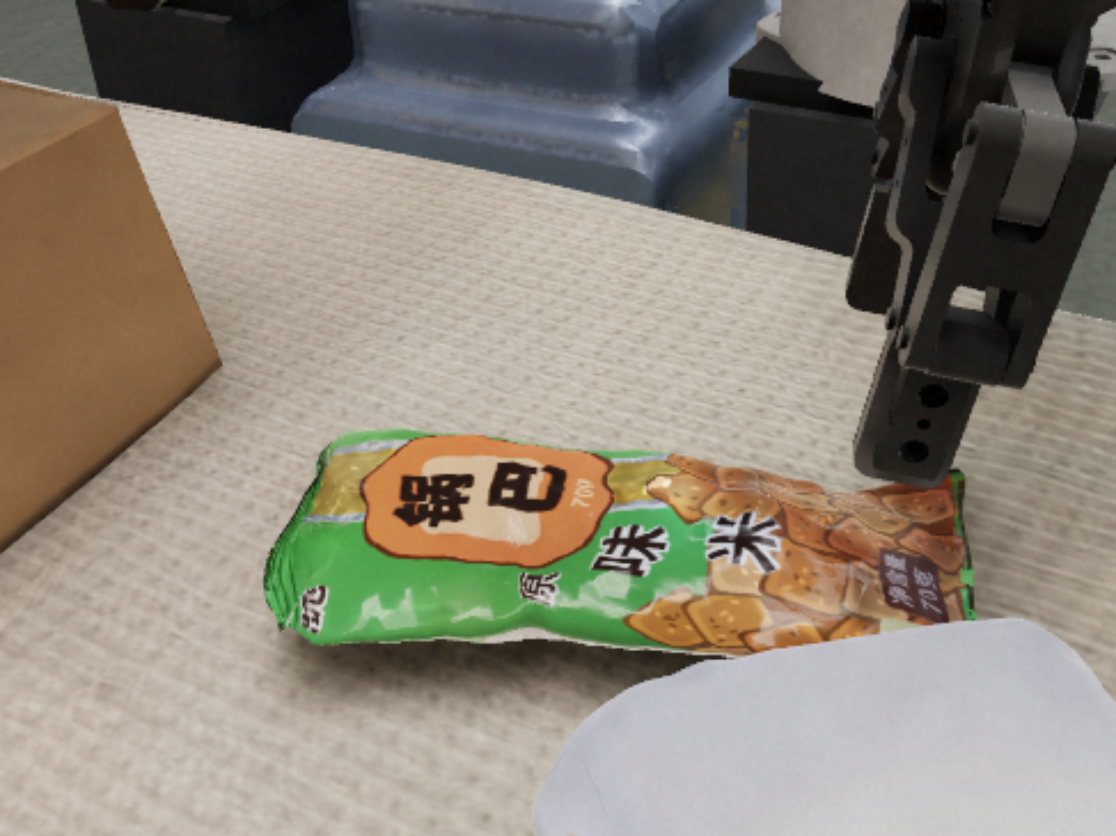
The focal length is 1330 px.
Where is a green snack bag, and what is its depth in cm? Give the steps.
Position in the image: (468, 555)
Endpoints: (279, 534), (968, 554)
Size in pixels = sqrt((968 - 279)^2 + (554 - 534)^2) = 689 px
Physical size ≈ 19.3 cm
Depth = focal length * physical size / size in pixels = 1330 * 19.3 / 689 = 37.3 cm
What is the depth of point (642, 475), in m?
0.39
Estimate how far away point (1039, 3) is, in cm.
26.2
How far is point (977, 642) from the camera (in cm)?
22.6
